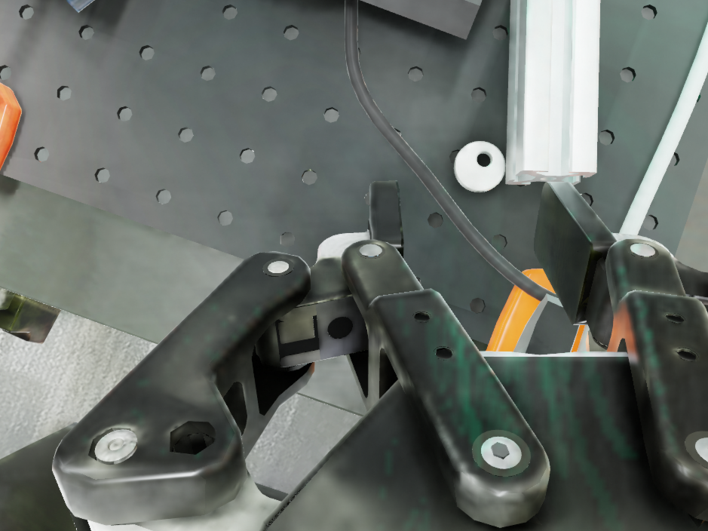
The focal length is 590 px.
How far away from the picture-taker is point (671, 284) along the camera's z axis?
107mm

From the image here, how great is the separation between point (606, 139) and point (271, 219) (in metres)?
0.132

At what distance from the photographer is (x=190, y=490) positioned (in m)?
0.073

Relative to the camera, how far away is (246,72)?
22.8cm

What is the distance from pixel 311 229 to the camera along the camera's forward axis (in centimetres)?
22.4

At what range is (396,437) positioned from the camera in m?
0.080

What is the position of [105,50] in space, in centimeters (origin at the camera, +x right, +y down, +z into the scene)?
(-9.7, -8.4, 23.0)

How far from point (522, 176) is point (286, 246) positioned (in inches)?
3.63

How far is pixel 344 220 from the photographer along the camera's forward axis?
0.224m

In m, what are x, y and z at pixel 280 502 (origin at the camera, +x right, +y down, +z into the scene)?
(-0.010, 0.031, 0.078)

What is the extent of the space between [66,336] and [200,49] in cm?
105.5

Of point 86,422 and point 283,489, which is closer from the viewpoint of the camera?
point 86,422

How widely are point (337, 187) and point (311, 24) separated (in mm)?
64

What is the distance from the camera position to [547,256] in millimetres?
155

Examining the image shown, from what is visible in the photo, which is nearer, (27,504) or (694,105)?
(694,105)

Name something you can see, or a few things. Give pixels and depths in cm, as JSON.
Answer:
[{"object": "white disc", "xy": [476, 183], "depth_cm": 21.9}]

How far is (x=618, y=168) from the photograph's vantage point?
22.2cm

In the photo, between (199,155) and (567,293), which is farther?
(199,155)
